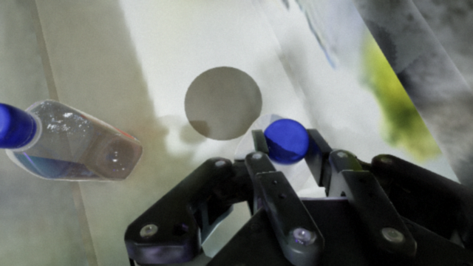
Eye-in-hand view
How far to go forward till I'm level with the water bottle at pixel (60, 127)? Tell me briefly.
Around 3.4 centimetres forward.
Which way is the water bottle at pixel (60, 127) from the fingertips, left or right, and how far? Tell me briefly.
Looks like 17.3 centimetres to the left.
